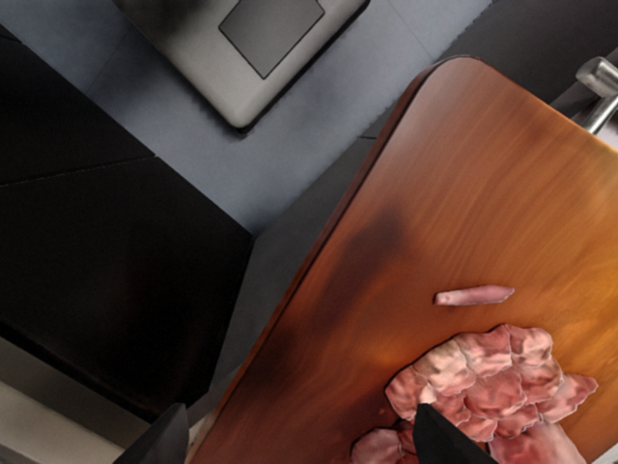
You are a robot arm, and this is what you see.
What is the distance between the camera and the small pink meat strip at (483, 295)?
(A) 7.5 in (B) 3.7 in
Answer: (A)
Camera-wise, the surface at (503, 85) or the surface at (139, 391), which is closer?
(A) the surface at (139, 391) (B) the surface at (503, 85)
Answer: (B)
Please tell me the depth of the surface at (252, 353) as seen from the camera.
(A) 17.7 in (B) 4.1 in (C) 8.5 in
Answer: (C)
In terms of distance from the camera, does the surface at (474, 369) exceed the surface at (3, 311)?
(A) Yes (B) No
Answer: (B)
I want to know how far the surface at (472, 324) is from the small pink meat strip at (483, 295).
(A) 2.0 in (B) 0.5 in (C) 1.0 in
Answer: (C)
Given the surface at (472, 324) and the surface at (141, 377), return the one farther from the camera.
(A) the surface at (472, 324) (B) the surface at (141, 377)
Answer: (B)
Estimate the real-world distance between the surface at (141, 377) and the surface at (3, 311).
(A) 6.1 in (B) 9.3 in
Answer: (A)
